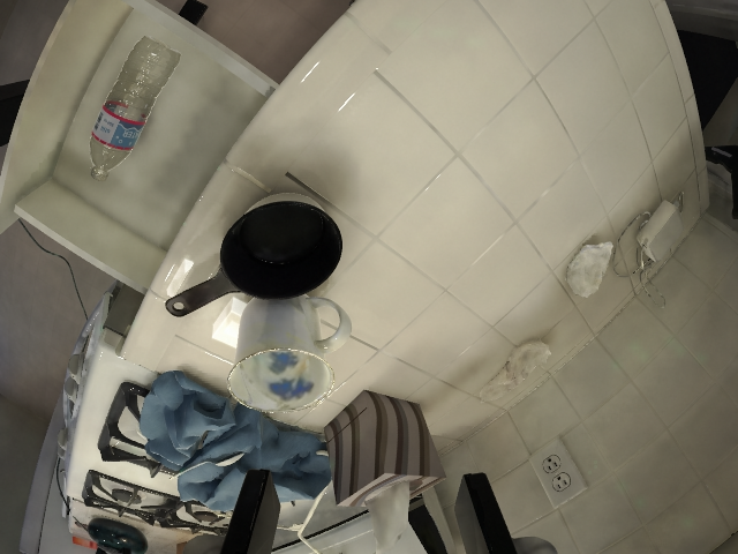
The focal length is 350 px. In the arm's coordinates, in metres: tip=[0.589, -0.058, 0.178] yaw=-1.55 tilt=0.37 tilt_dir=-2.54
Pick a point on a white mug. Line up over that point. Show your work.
White mug: at (283, 331)
Spot straight below the gripper: (310, 202)
Offset right in the picture ≈ -0.035 m
Offset up in the picture ≈ -0.075 m
Picture right, in the arm's axes = (cos(yaw), sin(yaw)) = (cos(-1.55), sin(-1.55)) = (0.021, -1.000)
Picture up, in the arm's axes = (-sin(yaw), cos(yaw)) = (1.000, 0.021)
Move = offset right × picture right + offset up × picture up = -0.035 × (0.021, -1.000) + (-0.075) × (1.000, 0.021) = (-0.076, 0.033) m
Goal = tip + move = (0.589, -0.058) + (-0.076, 0.033) = (0.513, -0.025) m
Distance to move = √((-0.076)² + 0.033²) = 0.083 m
Lined up already (within 0.02 m)? 0.083 ≥ 0.02, so no
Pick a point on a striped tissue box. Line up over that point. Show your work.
Striped tissue box: at (375, 427)
Spot straight below the gripper: (310, 202)
Offset right in the picture ≈ 0.046 m
Offset up in the picture ≈ -0.278 m
Picture right, in the arm's axes = (cos(yaw), sin(yaw)) = (cos(-1.55), sin(-1.55)) = (0.021, -1.000)
Picture up, in the arm's axes = (-sin(yaw), cos(yaw)) = (1.000, 0.021)
Move = offset right × picture right + offset up × picture up = 0.046 × (0.021, -1.000) + (-0.278) × (1.000, 0.021) = (-0.277, -0.052) m
Goal = tip + move = (0.589, -0.058) + (-0.277, -0.052) = (0.312, -0.110) m
Distance to move = √((-0.277)² + (-0.052)²) = 0.282 m
Lined up already (within 0.02 m)? 0.282 ≥ 0.02, so no
